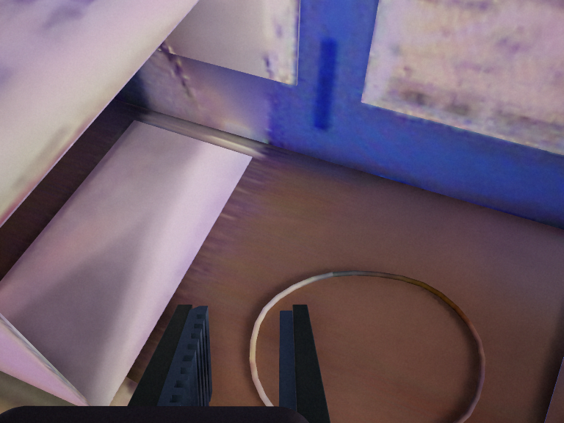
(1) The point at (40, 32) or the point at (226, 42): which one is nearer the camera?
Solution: the point at (40, 32)
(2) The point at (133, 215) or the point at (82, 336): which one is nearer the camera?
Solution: the point at (82, 336)
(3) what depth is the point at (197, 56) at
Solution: 17.1 centimetres
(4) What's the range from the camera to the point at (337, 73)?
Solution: 15.7 centimetres
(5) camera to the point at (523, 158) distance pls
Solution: 15.6 centimetres
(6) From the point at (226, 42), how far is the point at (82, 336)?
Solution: 10.0 centimetres
